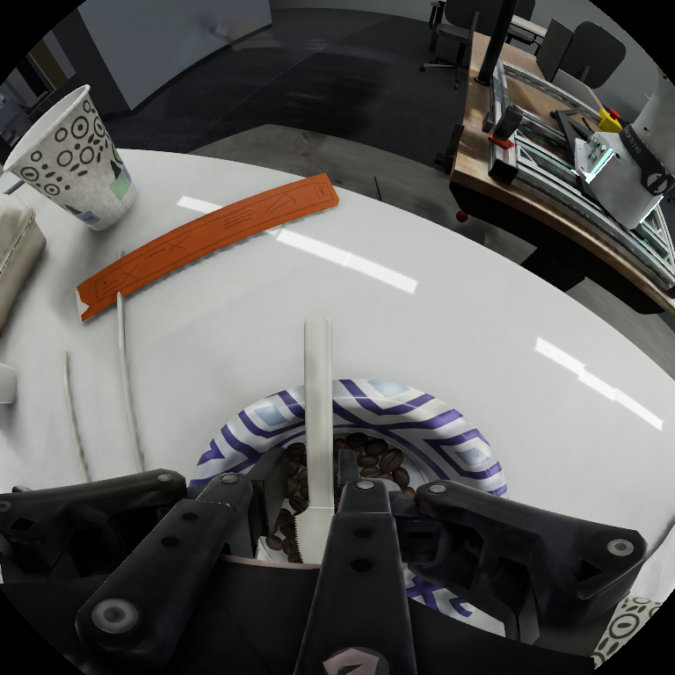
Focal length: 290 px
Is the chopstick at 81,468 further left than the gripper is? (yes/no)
Yes.
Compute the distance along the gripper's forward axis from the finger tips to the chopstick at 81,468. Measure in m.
0.022 m.
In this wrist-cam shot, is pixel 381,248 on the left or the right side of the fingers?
Right.
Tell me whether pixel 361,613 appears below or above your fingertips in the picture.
Below.
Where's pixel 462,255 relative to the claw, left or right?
Right.
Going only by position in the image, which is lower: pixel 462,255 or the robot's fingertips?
The robot's fingertips.
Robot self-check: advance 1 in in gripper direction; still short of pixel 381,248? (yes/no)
Yes.
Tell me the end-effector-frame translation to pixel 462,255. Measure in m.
Right: 0.095 m, up: 0.116 m and forward: 0.054 m.
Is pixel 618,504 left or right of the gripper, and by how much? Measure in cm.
Right: 23.6 cm.
